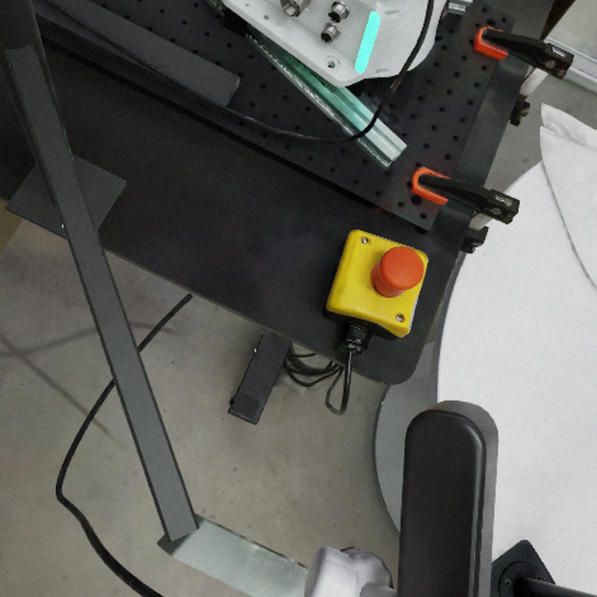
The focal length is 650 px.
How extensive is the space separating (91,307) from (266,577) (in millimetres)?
159

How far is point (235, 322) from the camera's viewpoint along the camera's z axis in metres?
1.457

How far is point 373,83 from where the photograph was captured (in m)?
0.677

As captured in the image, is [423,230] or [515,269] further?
[515,269]

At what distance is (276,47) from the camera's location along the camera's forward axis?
636 millimetres

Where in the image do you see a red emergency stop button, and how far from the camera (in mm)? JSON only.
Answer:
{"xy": [392, 265], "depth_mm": 526}

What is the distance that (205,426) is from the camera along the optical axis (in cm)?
138.6

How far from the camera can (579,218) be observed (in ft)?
2.811

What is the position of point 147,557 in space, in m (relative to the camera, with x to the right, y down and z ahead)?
(-0.297, 0.508, 1.298)

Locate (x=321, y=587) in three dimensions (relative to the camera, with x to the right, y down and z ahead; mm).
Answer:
(9, 114, 262)

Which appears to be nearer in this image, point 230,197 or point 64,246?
point 230,197

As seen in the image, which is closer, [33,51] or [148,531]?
[33,51]

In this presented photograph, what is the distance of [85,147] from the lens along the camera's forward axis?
1.990 ft

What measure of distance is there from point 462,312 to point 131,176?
0.427m

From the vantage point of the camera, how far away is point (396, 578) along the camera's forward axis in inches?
54.63

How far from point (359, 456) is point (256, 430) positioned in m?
0.234

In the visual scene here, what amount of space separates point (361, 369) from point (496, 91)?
36.0cm

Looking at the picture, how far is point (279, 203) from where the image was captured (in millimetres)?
632
